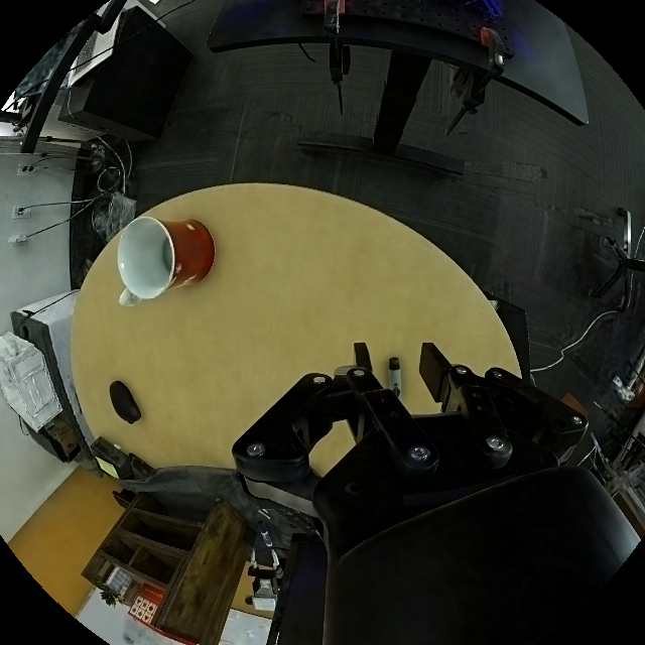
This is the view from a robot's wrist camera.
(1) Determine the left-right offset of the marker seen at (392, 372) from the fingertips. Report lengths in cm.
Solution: Looks like 3.8 centimeters to the right.
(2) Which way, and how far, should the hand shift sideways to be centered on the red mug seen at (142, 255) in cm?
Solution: About 28.0 centimeters to the left, I think.
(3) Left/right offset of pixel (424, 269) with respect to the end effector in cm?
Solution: Maybe 7.1 centimeters to the right.
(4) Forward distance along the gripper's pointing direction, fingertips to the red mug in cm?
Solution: 12.6 centimeters or so.
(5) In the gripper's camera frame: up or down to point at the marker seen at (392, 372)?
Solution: Shift down, then it points at the marker seen at (392, 372).
